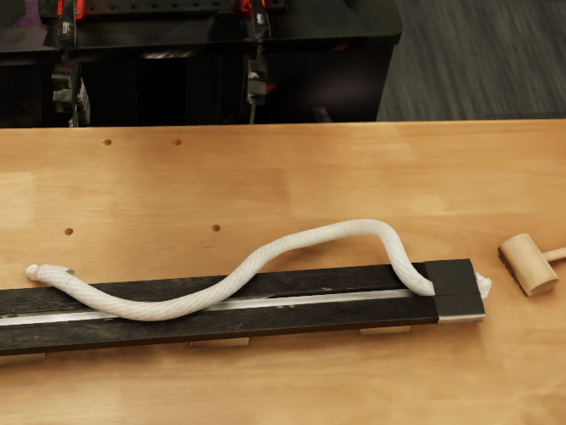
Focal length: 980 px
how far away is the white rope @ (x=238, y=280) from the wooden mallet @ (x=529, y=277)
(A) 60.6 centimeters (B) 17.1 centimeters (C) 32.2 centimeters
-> (C) 32.2 centimeters
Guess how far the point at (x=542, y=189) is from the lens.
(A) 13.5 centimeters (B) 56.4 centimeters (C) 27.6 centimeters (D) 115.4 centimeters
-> (D) 115.4 centimeters
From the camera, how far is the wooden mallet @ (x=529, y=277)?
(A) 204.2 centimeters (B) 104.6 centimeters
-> (B) 104.6 centimeters
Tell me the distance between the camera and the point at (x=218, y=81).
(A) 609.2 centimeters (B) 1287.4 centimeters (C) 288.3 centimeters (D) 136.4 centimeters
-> (D) 136.4 centimeters
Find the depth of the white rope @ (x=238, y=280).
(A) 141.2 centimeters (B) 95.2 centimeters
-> (B) 95.2 centimeters
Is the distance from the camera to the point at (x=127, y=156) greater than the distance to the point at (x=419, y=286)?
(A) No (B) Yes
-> (B) Yes
